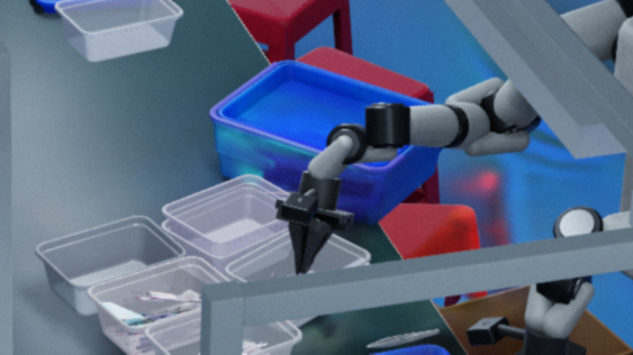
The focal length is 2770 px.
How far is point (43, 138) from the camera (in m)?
4.426
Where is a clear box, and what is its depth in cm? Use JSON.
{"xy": [142, 236], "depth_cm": 410.3}
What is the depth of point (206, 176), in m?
4.346
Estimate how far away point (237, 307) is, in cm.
237.0
